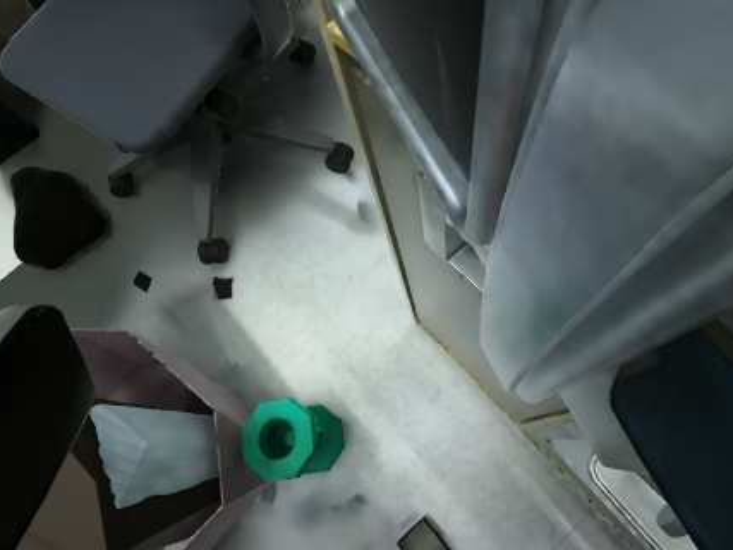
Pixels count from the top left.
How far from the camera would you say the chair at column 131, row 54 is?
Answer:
761 mm
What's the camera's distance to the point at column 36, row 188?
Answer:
1147 mm
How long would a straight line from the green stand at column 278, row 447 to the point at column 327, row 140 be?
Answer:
676 mm
